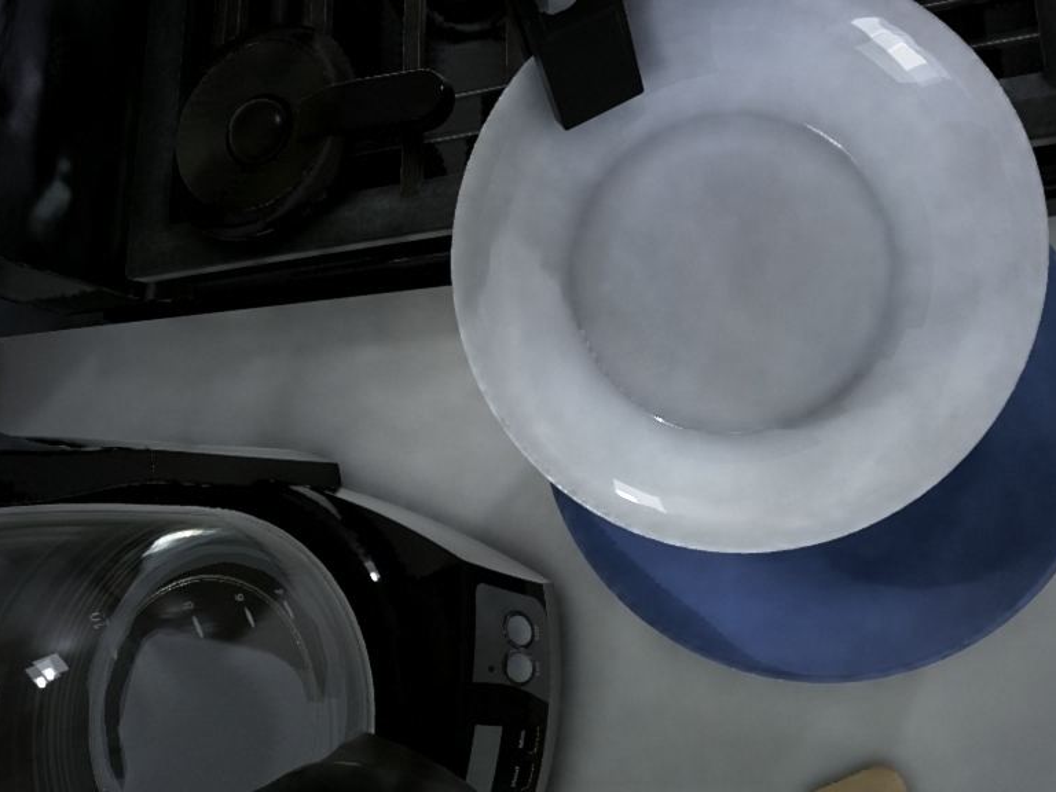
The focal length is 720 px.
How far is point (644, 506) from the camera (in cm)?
17.6
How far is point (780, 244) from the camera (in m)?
0.195
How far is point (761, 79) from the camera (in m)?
0.184
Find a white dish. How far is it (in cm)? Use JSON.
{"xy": [774, 233], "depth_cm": 19.5}
